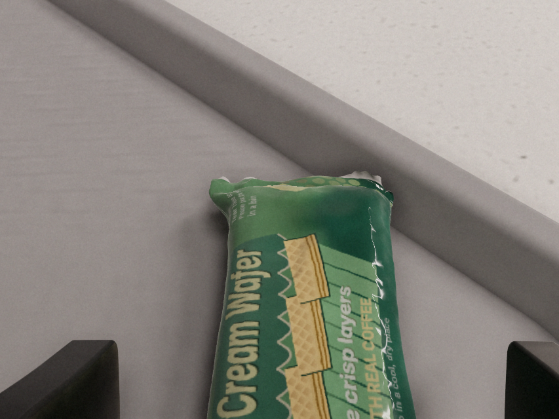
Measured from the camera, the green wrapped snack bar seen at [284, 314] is eleven centimetres away.
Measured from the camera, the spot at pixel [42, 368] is eight centimetres away.
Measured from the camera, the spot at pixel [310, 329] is eleven centimetres away.
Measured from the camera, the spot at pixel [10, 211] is seventeen centimetres away.
